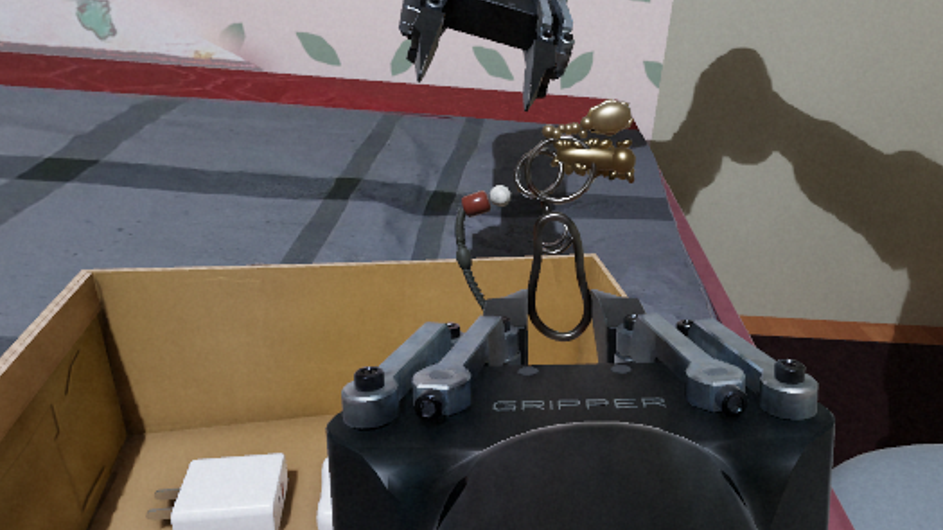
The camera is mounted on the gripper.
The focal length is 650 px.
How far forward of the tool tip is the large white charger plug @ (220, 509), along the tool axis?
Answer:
7.4 cm
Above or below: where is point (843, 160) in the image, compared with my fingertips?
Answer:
Above
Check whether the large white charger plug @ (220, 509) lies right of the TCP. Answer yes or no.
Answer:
No
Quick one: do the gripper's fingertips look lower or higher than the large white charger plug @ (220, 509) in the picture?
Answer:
Higher
